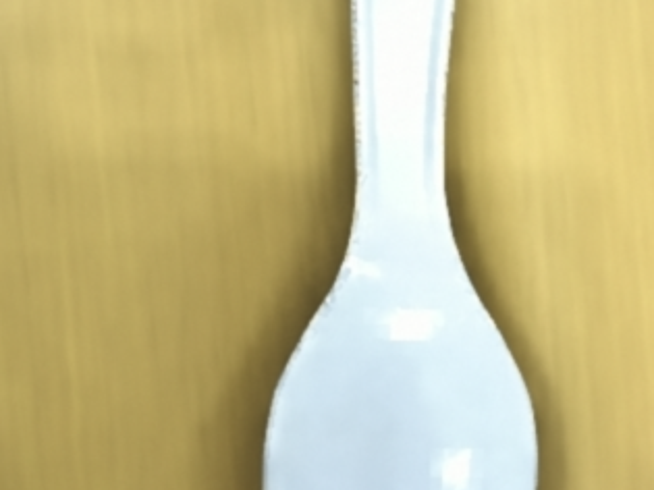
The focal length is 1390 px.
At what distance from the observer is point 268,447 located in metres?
0.12

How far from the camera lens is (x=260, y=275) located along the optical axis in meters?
0.14

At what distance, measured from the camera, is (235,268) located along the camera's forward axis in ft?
0.45

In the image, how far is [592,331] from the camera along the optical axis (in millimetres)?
139

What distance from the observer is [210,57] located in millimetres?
136

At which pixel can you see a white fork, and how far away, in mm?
[387,416], 124 mm

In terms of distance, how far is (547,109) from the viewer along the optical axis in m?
0.14

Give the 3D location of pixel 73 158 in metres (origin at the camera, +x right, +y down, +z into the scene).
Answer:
(-0.025, -0.009, 0.136)

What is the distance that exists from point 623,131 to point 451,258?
0.081 ft

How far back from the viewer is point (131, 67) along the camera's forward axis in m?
0.14

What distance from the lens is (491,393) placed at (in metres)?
0.12

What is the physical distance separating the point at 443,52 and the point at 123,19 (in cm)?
3.1

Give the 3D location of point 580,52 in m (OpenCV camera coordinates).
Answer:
(0.025, -0.019, 0.138)

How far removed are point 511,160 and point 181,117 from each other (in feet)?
0.11

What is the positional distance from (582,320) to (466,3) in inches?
1.31
